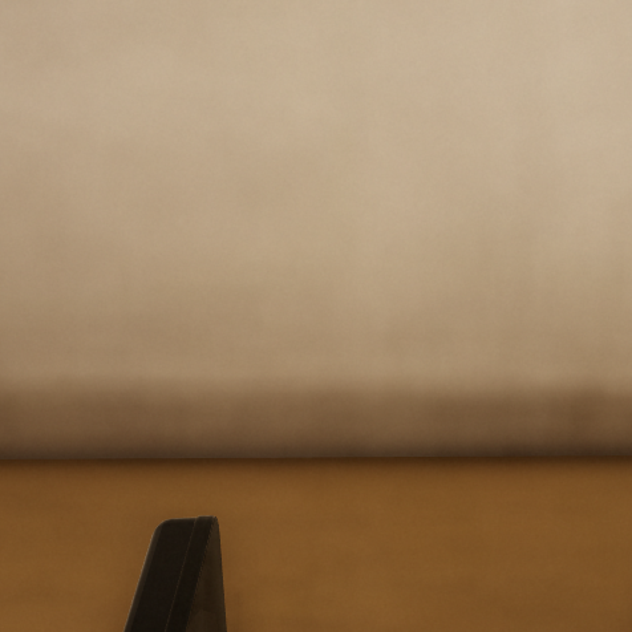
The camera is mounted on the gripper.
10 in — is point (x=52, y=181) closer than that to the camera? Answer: Yes.
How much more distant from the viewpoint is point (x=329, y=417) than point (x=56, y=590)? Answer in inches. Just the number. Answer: 1.0
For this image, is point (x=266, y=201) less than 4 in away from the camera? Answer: No.
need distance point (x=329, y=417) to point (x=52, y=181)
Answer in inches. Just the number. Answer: 2.1
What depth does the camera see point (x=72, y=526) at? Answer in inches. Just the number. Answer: 6.5
